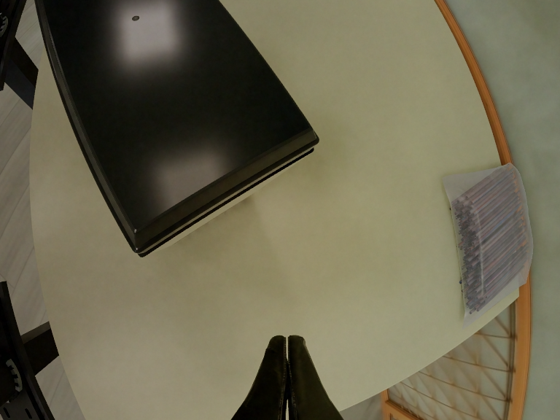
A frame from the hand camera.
Distance from the jaw tips to the black box lid along the approach axis (inches)? Return JSON.

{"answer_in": 3.0}

The gripper needs to line up with the black box lid; what side-to-side move does that take (inches)? Return JSON. Count right as positive.

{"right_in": -2.1}

Please give the three-axis offset from the jaws to the point at column 382, row 111. Measure in inches. Return JSON. Use signs: + is right and up and forward.

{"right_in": 5.7, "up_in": 1.6, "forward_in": 13.9}

Tell me how to nudge the arm so it's aiming right at the point at column 236, row 360. Measure in inches. Return JSON. Use signs: + is right and up.

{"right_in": -2.1, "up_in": -7.7}

Looking at the wrist feed, should the fingers be moved up or down to point at the black box lid? Return JSON.

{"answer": "up"}

Which way is the point at column 105, row 137 from the fingertips, left or right, and how far (inches)? Return JSON. Use signs: + is right.

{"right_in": -3.3}

